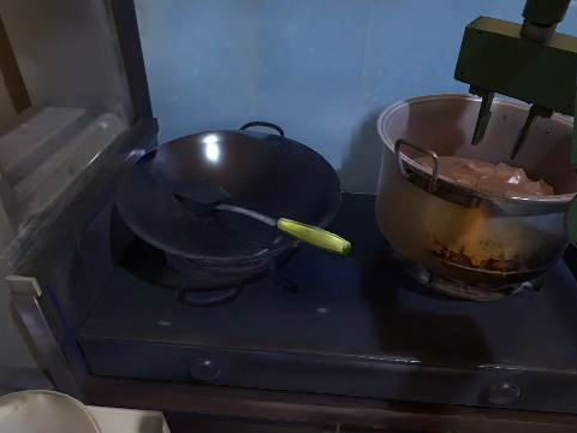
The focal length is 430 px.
Q1. The meat @ (536, 190) and point (326, 385): distance in cm? Just the number.
A1. 42.9

Q2. The green handled wok spatula @ (299, 232) and point (547, 266): distance in cm? Just the number.
A2. 32.5

Q3. Point (144, 333) and point (560, 200): distance in cm? Just the number.
A3. 51.7

Q4. Point (93, 363) and point (575, 290): distance in cm? Just the number.
A4. 70.6

